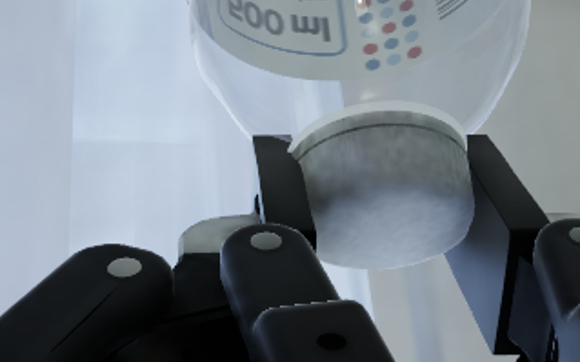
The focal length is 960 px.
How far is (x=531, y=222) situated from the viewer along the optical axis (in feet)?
0.452

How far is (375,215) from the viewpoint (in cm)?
15.0

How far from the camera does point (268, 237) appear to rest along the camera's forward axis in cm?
12.4

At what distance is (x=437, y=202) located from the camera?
0.148 metres

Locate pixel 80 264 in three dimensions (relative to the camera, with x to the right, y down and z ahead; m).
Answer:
(-0.026, 0.010, 0.118)

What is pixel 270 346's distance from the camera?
98 mm

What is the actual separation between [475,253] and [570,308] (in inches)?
1.58

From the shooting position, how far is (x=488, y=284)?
0.146 metres

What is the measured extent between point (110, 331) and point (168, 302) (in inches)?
0.41

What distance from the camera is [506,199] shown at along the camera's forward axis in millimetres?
144

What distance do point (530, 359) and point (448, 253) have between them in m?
0.033

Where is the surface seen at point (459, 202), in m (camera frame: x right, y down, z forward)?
(0.026, 0.003, 0.149)

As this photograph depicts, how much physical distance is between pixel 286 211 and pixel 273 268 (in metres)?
0.021

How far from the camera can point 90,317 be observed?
0.108 m

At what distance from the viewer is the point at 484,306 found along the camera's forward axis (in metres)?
0.148

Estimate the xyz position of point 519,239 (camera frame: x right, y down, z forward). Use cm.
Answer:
(3.2, 0.8, 13.6)
